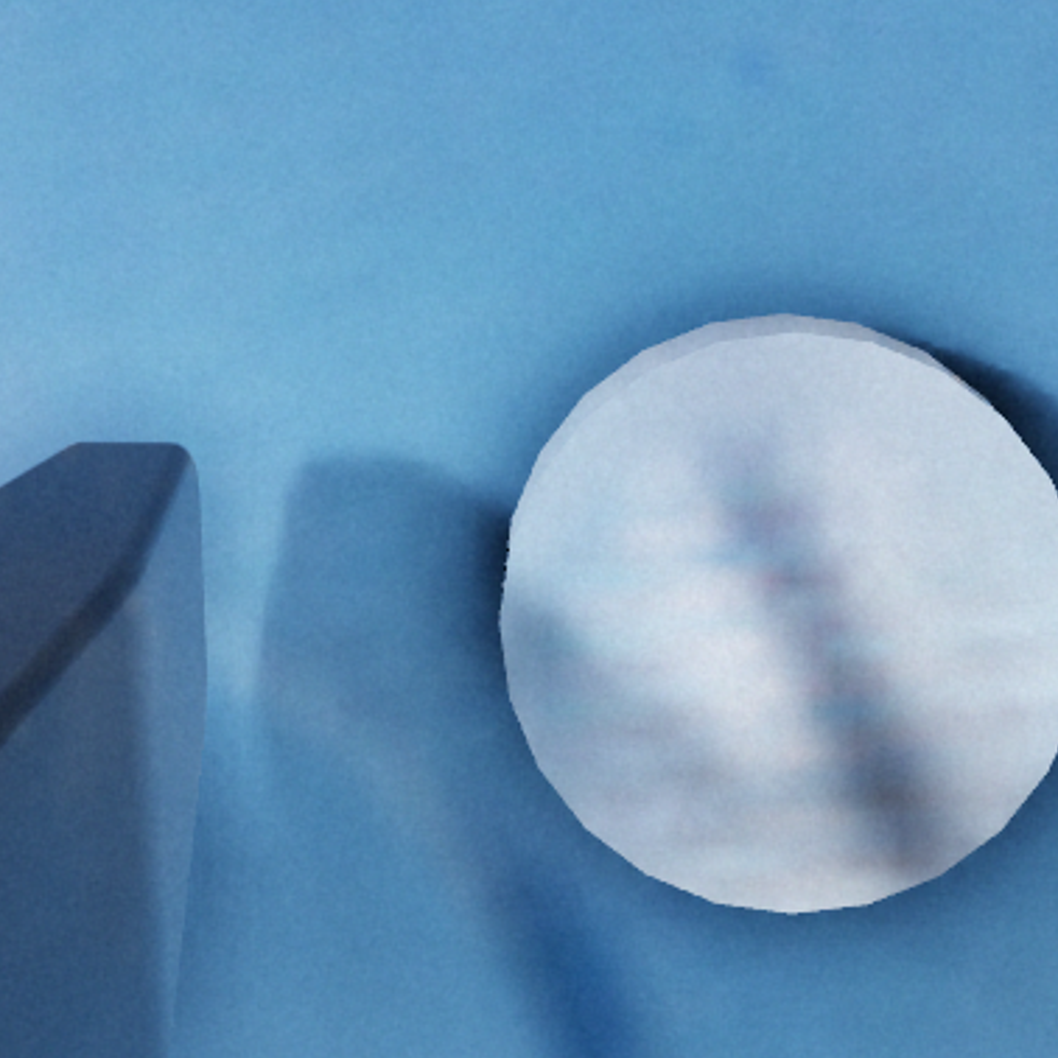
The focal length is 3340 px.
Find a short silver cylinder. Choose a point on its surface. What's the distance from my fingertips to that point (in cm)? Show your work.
Where the fingertips would meet: pixel (788, 600), depth ≈ 11.2 cm
Short silver cylinder: pixel (874, 692), depth ≈ 11.4 cm
Ahead = object depth − fingertip depth = 11.4 − 11.2 = 0.2 cm
Right of the fingertips ≈ 0.3 cm
Down from the fingertips ≈ 0.3 cm
Total distance = √(ahead² + right² + down²) = √(0.2² + 0.3² + 0.3²) = 0.5 cm
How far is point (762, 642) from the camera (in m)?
0.114
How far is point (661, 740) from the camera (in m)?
0.114
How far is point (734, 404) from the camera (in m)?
0.113
